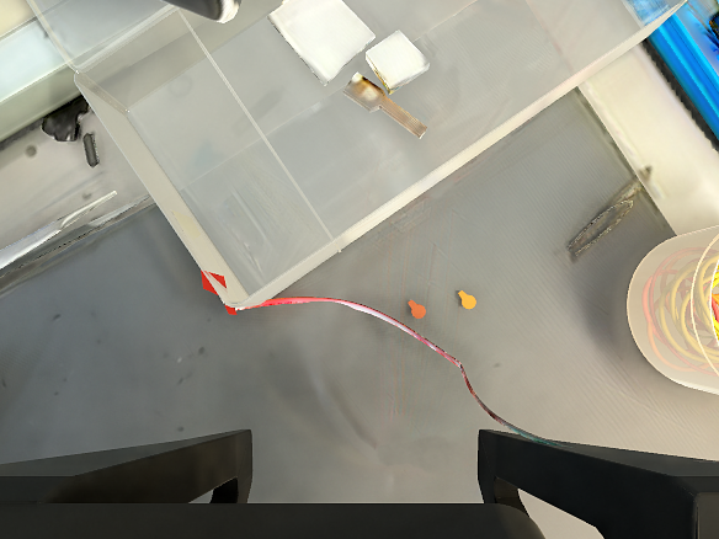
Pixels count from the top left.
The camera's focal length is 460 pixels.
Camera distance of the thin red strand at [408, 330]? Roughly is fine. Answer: 17 cm, roughly.
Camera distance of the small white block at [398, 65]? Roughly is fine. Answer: 19 cm, roughly.
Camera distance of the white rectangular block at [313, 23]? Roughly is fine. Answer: 19 cm, roughly.
